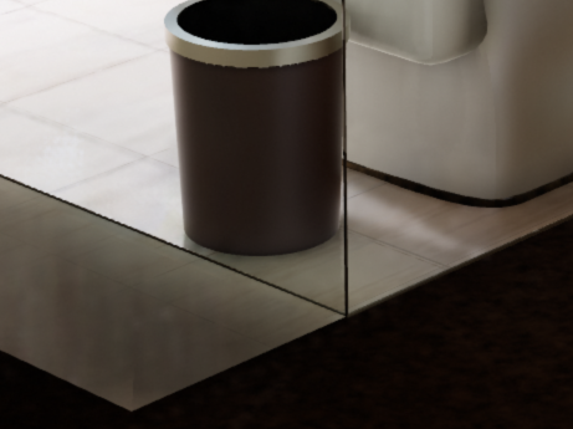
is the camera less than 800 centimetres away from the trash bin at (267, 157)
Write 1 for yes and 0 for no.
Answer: 1
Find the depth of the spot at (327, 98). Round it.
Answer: Approx. 360 centimetres.
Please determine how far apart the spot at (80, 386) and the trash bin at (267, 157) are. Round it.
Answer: Approx. 43 centimetres.
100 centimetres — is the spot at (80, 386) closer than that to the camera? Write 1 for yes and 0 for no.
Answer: 0
